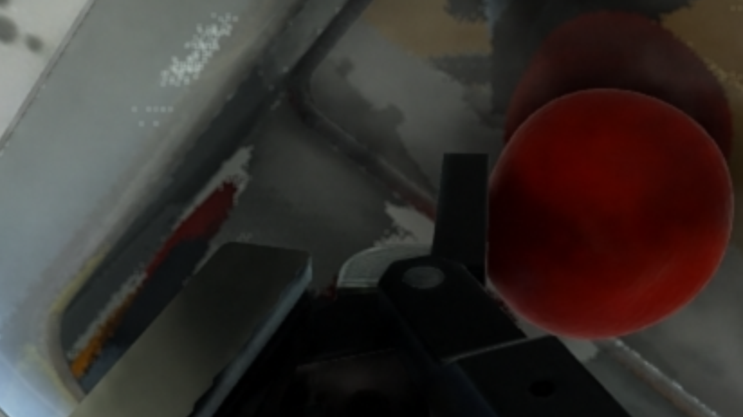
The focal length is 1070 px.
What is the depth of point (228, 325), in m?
0.105
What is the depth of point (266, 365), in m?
0.110
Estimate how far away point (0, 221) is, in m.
0.121
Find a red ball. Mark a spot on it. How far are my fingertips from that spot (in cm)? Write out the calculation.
Where the fingertips would meet: pixel (665, 190), depth ≈ 17.3 cm
Red ball: pixel (601, 228), depth ≈ 15.1 cm
Ahead = object depth − fingertip depth = 15.1 − 17.3 = -2.2 cm
Right of the fingertips ≈ -1.2 cm
Down from the fingertips ≈ 0.6 cm
Distance = √(ahead² + right² + down²) = √((-2.2)² + (-1.2)² + 0.6²) = 2.6 cm
